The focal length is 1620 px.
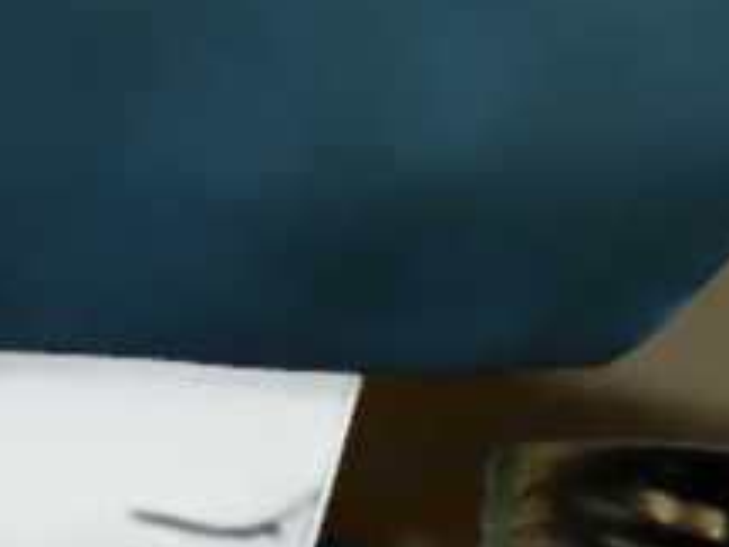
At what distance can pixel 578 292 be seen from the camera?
260mm

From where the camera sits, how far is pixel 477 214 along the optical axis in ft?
0.753

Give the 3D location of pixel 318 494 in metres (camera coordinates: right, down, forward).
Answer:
(-0.009, 0.045, 0.329)

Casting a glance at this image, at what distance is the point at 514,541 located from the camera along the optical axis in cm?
57.0

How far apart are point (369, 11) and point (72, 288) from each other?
3.93 inches

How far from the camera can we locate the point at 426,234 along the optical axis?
0.237m

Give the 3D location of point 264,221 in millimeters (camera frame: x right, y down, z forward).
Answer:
(-14, -7, 233)

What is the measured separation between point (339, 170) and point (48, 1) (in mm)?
45

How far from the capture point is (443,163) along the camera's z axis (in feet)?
0.703

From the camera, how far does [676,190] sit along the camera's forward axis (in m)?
0.220

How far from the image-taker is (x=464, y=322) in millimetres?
273

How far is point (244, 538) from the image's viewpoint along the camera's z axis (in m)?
0.324

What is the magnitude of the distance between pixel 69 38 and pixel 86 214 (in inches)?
1.85

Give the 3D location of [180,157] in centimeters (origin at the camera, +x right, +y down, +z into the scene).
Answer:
(-2.5, -1.6, 22.1)

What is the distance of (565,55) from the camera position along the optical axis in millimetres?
188
